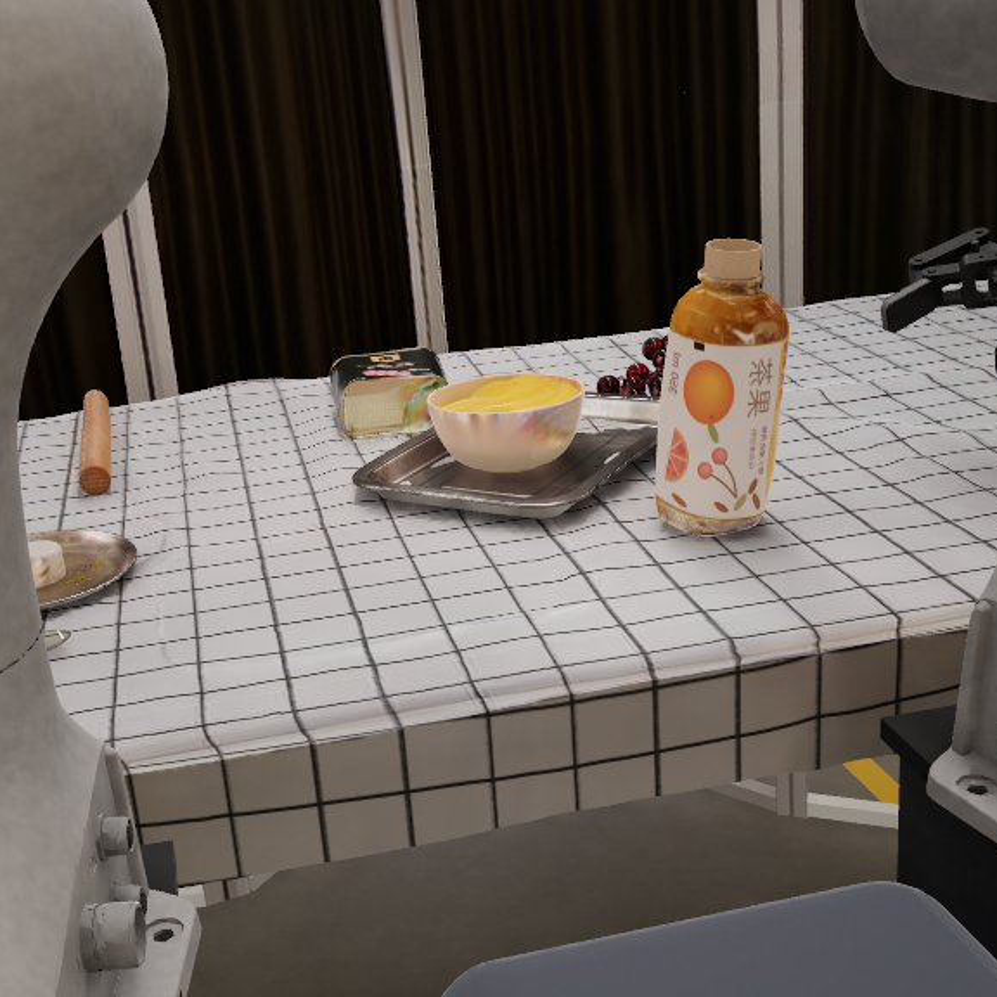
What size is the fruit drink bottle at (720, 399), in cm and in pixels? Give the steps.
Actual size ≈ 18.5 cm
Edge pixels: (705, 536), (739, 239)
Apparent size = sqrt((739 - 705)^2 + (536 - 239)^2) = 299 px
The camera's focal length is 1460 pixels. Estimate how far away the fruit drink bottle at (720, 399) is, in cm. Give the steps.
Distance = focal length * actual size / apparent size = 1460 * 18.5 / 299 = 90.3 cm
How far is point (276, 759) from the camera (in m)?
0.73
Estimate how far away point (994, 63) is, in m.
0.55
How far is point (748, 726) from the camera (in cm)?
77.6
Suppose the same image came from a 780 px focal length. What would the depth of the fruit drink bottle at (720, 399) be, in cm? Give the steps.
Distance = focal length * actual size / apparent size = 780 * 18.5 / 299 = 48.3 cm
